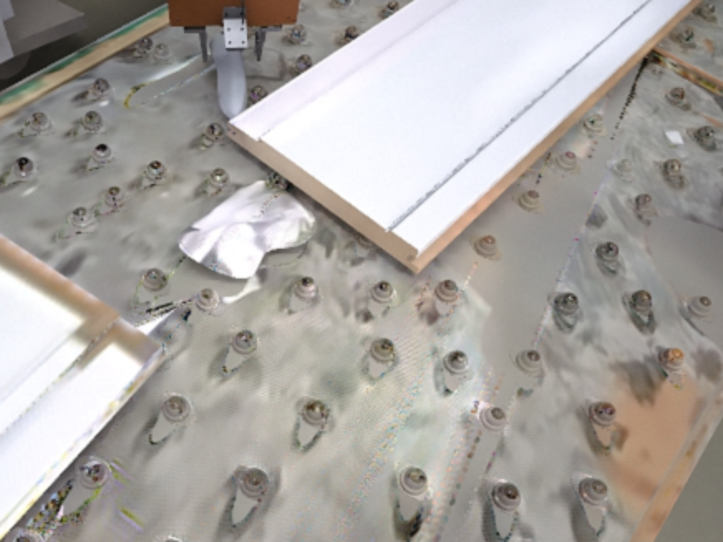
range the crumpled white cloth at (x=237, y=236) to the long white board at (x=378, y=110): 25.4 centimetres
spatial distance pixel (x=78, y=221) to pixel (x=314, y=204): 27.9 centimetres
the long white board at (x=378, y=110) z-depth: 85.1 centimetres
depth at pixel (x=402, y=168): 79.8 centimetres
range pixel (x=377, y=58) to pixel (x=402, y=168): 20.1 centimetres
depth of pixel (x=67, y=468): 58.4 centimetres
distance from pixel (x=67, y=468) to pixel (x=415, y=169): 50.2 centimetres
the crumpled white cloth at (x=237, y=236) distance from lens: 74.3 centimetres
